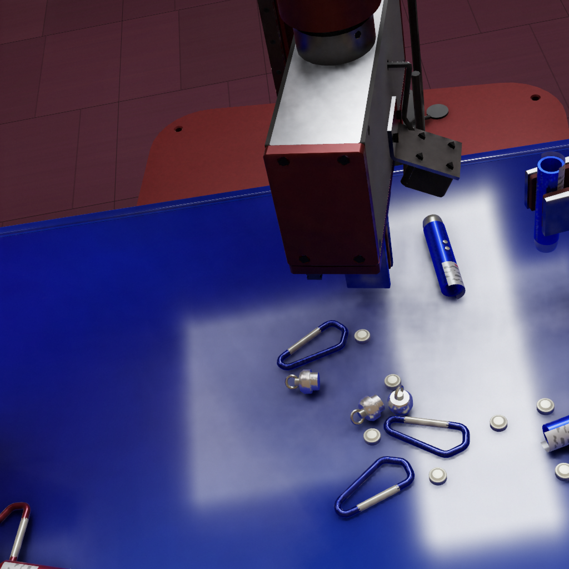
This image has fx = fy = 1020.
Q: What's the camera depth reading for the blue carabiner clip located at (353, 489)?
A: 50.5 centimetres.
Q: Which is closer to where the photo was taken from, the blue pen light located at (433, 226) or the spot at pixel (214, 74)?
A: The blue pen light located at (433, 226).
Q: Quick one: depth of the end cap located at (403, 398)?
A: 52.9 centimetres.
